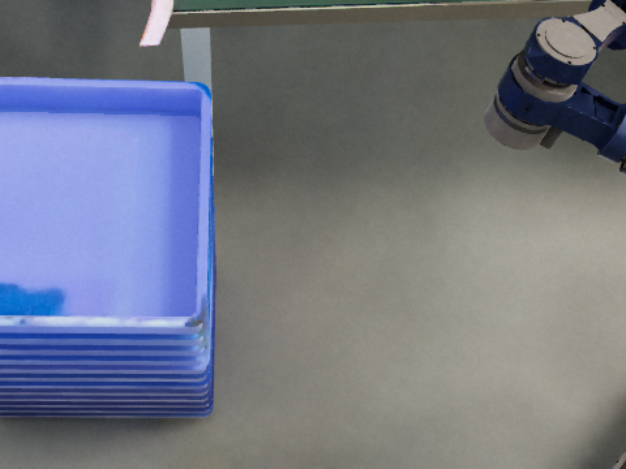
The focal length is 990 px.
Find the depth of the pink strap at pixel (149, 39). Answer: 111 cm
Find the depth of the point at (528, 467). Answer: 175 cm
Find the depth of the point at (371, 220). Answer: 187 cm
